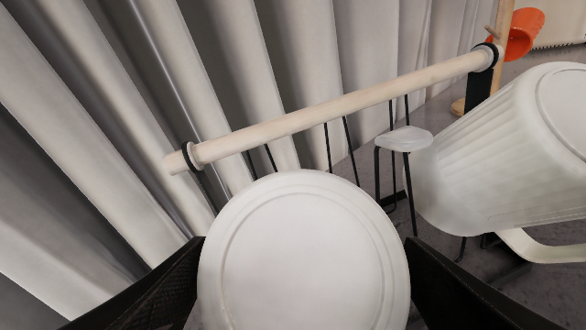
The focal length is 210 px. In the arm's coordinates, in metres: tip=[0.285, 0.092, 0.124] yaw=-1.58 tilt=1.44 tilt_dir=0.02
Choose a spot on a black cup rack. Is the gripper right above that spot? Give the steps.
Black cup rack: pixel (234, 144)
Where the gripper would land: (326, 319)
Gap right in the image ≈ -0.028 m
Gap up in the image ≈ 0.049 m
Image right, in the arm's axes = (cos(yaw), sin(yaw)) = (cos(-1.58), sin(-1.58)) = (-0.009, -1.000)
Image up, in the arm's axes = (-sin(yaw), cos(yaw)) = (1.000, -0.009)
Move = gap right × image right + gap up × image up = -0.028 × (-0.009, -1.000) + 0.049 × (1.000, -0.009) = (0.049, 0.028) m
Goal = tip + move = (0.285, 0.092) + (0.049, 0.028) = (0.334, 0.120) m
Distance to move = √(0.049² + 0.028²) = 0.056 m
Lined up (within 0.02 m)? 0.056 ≥ 0.02, so no
